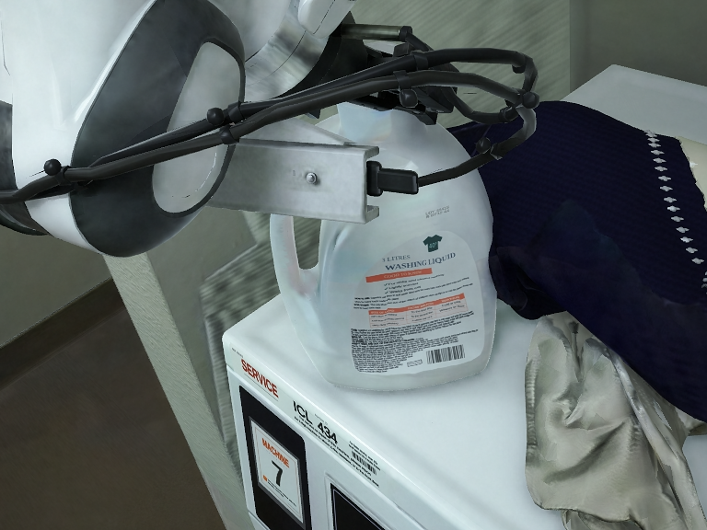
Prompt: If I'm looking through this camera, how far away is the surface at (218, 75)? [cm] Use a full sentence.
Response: The distance between the lens and the surface at (218, 75) is 33.4 cm.

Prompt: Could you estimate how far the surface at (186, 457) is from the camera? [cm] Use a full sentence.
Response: The camera sees the surface at (186, 457) at a depth of 218.4 cm.

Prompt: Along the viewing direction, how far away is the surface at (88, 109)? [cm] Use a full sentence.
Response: Relative to the camera, the surface at (88, 109) sits at a depth of 30.2 cm.

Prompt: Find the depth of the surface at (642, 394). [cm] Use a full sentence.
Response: The z-distance from the camera to the surface at (642, 394) is 60.8 cm.

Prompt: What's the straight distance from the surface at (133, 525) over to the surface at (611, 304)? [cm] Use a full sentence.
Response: The 3D distance between the surface at (133, 525) and the surface at (611, 304) comes to 171.7 cm.

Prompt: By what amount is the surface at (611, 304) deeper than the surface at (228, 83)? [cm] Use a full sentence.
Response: Compared with the surface at (228, 83), the surface at (611, 304) is farther from the lens by 28.1 cm.

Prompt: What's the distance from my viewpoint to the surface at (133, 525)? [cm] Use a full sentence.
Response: From the lens, the surface at (133, 525) is about 204.1 cm away.

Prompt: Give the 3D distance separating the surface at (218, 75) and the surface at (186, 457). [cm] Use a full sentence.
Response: The straight-line distance between the surface at (218, 75) and the surface at (186, 457) is 198.1 cm.

